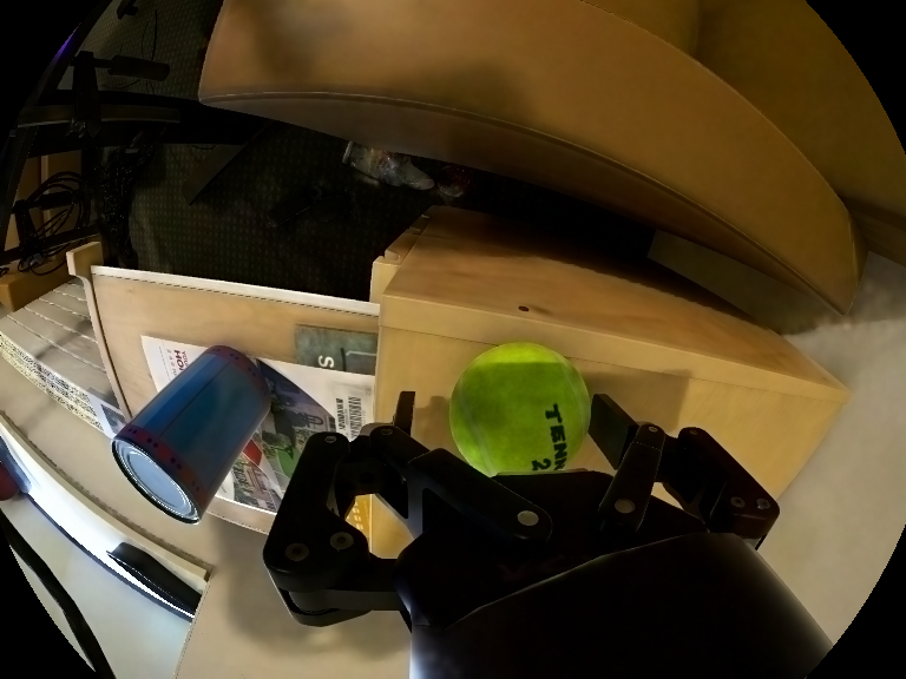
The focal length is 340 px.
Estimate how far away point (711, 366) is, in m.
0.177
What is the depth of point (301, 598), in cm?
5.3
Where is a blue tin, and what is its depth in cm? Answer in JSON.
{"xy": [209, 394], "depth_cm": 17.3}
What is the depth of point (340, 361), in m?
0.219
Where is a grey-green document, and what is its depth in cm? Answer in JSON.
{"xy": [359, 354], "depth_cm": 21.7}
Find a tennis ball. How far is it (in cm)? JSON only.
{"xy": [498, 411], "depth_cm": 12.5}
